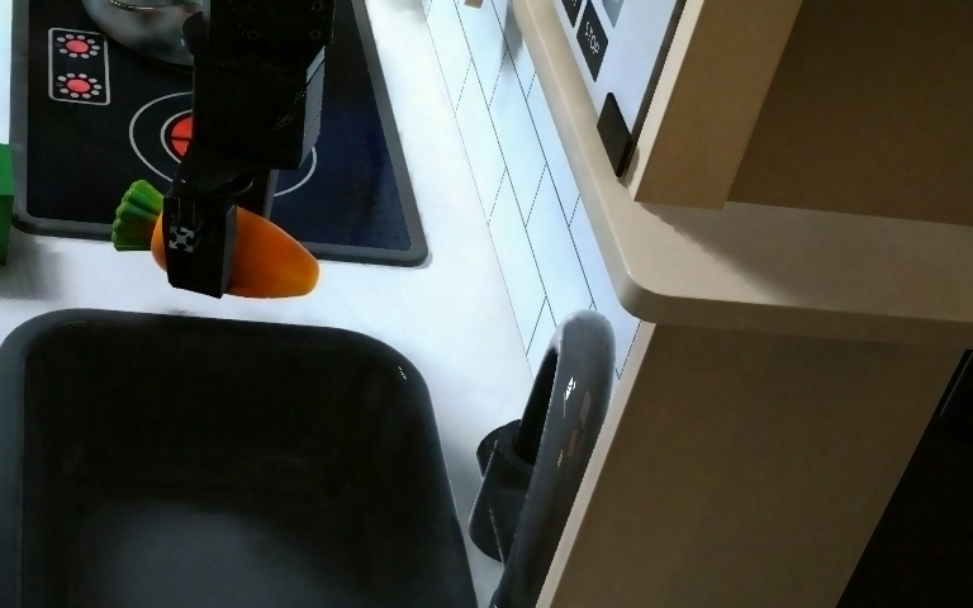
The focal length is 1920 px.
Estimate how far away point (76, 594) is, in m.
0.769
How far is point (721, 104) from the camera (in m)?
0.472
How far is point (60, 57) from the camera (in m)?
0.956
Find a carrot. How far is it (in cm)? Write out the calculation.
Location: (257, 250)
Endpoints: (269, 298), (280, 228)
Size in the image = sqrt((280 - 269)^2 + (298 - 228)^2) = 71 px
Actual size ≈ 3.0 cm
Distance from the camera = focal length * actual size / size in the image = 1920 * 3.0 / 71 = 81.1 cm
